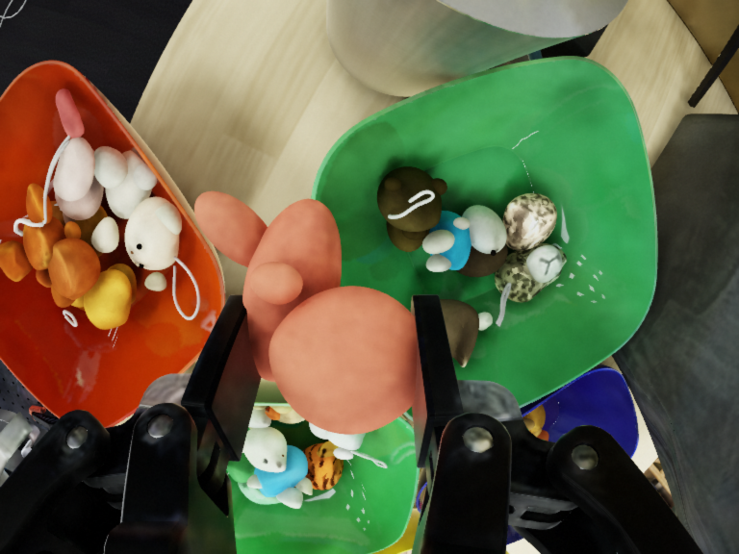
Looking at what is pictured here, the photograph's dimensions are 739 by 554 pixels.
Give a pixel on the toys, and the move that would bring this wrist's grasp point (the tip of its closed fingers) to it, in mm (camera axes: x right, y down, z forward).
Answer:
(145, 222), offset (-121, -43, 87)

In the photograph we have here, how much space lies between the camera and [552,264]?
23.0cm

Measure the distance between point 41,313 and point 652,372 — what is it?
17.29 inches

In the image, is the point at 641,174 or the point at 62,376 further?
the point at 62,376

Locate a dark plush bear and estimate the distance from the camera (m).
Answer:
[408,207], 0.198 m

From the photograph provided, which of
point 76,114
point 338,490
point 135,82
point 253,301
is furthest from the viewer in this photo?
point 135,82

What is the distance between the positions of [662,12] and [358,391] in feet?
1.355

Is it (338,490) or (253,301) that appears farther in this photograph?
(338,490)

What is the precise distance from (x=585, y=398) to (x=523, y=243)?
0.186 m

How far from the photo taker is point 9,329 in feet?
0.578

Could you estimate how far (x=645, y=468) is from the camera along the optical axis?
445mm

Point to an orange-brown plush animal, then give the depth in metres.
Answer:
(47, 254), 0.166 metres

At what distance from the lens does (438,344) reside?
7.6 cm

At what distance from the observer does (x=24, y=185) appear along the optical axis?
175 millimetres

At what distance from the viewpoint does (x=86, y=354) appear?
22.2cm

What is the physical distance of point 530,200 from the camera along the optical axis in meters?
0.226

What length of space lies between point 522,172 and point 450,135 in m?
0.069

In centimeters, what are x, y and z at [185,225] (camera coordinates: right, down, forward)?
(-11.9, -3.3, 21.7)

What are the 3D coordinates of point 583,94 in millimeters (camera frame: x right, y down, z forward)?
(127, -108, 174)

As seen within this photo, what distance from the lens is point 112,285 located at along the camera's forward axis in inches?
7.74

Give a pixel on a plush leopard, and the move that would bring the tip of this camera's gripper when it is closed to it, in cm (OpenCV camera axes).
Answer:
(522, 266), offset (11.4, -1.9, 13.9)

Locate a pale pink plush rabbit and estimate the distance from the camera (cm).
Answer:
(69,174), 15.9 cm

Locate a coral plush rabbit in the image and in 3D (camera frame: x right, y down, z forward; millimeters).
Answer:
(312, 330), at (-11, 11, 72)
